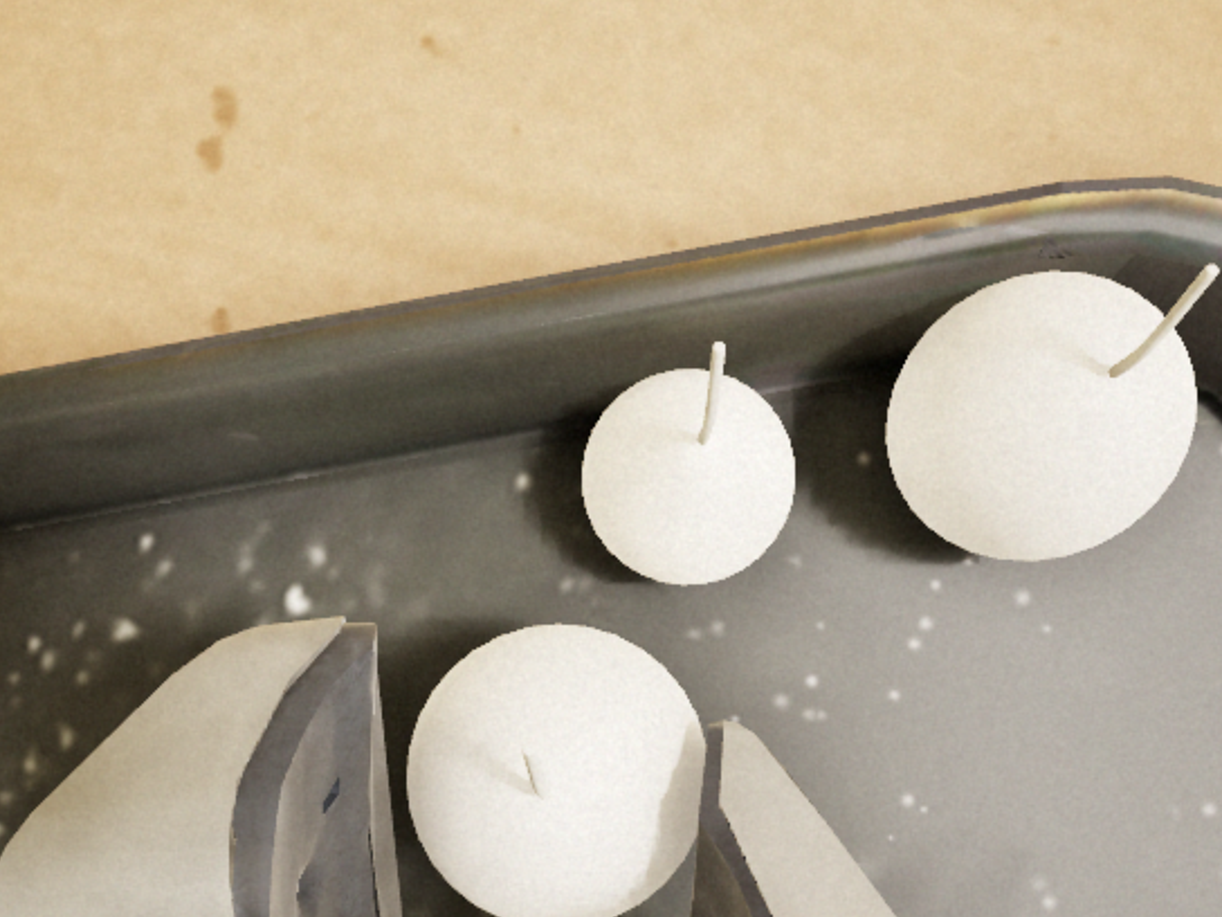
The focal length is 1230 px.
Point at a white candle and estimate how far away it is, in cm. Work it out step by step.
Location: (677, 504)
Endpoints: (593, 527), (783, 427)
Span in pixels = √((783 − 593)² + (527 − 427)²) = 215 px
Physical span ≈ 2.4 cm
Depth = focal length × physical span / span in pixels = 1230 × 2.4 / 215 = 13.7 cm
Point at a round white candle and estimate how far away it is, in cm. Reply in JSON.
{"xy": [526, 834], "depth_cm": 10.9}
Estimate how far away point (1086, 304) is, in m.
0.120
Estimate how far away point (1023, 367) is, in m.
0.120
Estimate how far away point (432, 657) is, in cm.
15.6
